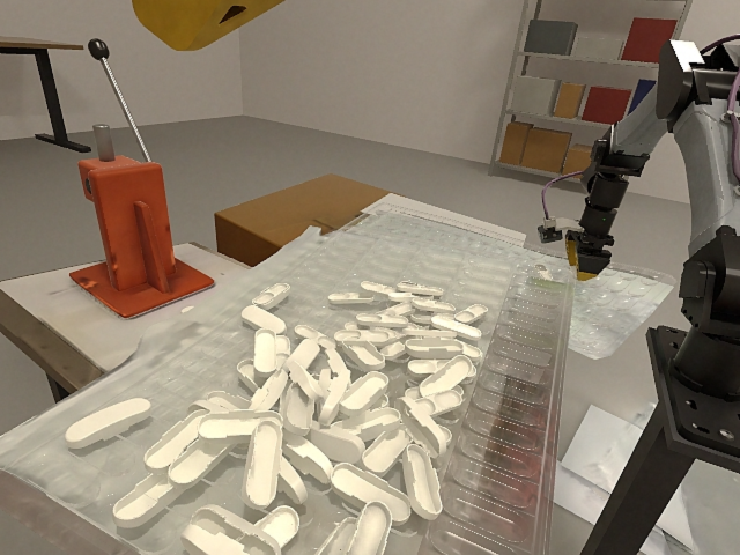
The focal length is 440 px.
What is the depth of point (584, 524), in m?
0.98
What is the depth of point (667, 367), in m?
0.48
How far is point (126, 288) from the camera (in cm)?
70.7
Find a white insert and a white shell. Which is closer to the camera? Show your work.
White insert: at (376, 340), depth ≈ 49.3 cm
White shell: at (274, 389), depth ≈ 40.3 cm
Depths: 40.3 < 49.3
Answer: white shell
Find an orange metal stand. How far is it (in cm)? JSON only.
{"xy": [134, 278], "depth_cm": 71.2}
